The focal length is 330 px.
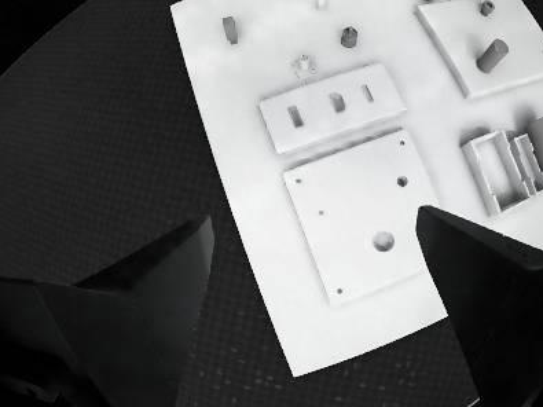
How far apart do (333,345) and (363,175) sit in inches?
5.38

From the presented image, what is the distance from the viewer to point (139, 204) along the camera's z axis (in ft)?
0.918

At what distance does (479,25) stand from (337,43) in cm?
15.1

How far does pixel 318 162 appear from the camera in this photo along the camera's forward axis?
0.833ft

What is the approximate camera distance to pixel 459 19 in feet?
0.831

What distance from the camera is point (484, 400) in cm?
6.2

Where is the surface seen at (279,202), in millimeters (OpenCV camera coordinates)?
(7, -1, 261)

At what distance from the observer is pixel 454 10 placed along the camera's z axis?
25.5cm

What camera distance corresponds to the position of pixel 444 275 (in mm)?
86

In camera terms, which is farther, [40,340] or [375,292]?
[375,292]

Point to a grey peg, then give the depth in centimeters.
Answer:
[483, 65], 23.7 centimeters

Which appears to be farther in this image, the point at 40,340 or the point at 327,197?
the point at 327,197

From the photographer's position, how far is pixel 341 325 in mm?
243

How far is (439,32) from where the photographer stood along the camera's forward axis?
0.253m

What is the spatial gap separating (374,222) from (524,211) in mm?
149

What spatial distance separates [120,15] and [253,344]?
37.8cm

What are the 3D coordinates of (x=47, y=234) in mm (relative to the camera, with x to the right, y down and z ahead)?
(-234, 31, 289)

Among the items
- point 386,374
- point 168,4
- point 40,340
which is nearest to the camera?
point 40,340
